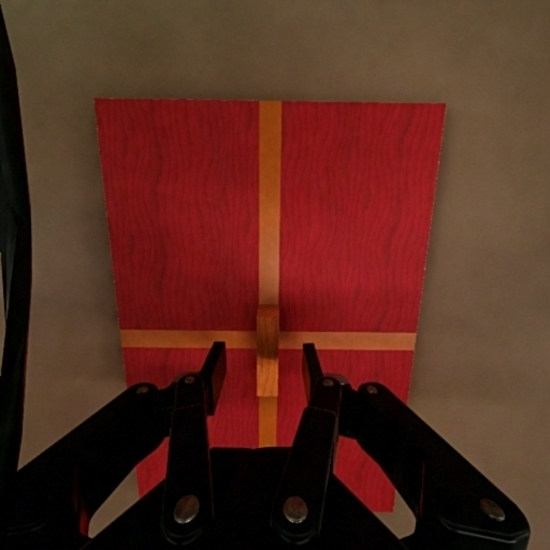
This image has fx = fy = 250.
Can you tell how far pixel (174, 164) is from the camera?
I'd say 16.5 centimeters.

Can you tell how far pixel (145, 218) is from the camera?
I'd say 17.2 centimeters.

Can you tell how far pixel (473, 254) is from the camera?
I'd say 19.8 centimeters.

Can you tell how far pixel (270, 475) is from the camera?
I'd say 7.6 centimeters.

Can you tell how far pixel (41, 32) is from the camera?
I'd say 16.8 centimeters.

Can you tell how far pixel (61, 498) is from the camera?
I'd say 6.6 centimeters.

